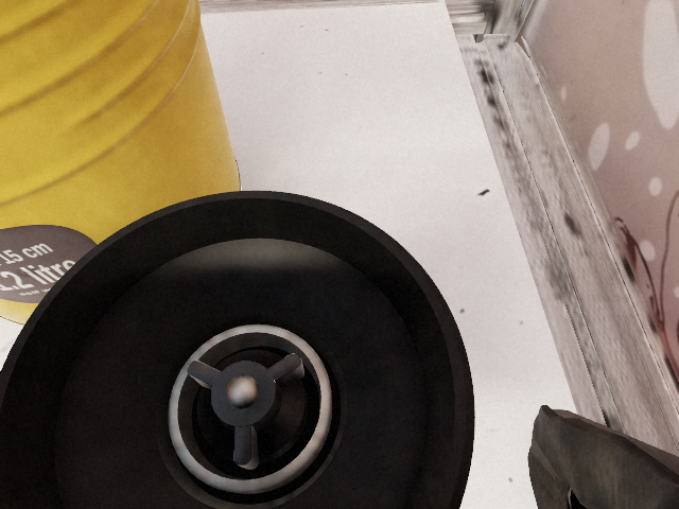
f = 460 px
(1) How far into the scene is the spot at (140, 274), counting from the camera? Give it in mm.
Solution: Looks like 74 mm.
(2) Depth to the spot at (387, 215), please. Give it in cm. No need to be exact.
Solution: Its depth is about 23 cm.
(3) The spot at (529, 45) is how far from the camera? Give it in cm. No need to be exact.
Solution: Approximately 34 cm.
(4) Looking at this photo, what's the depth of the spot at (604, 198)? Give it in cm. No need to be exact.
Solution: Estimated at 28 cm.
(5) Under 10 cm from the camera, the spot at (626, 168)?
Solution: No.
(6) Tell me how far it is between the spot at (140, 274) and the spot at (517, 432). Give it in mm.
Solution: About 159 mm, straight-line.
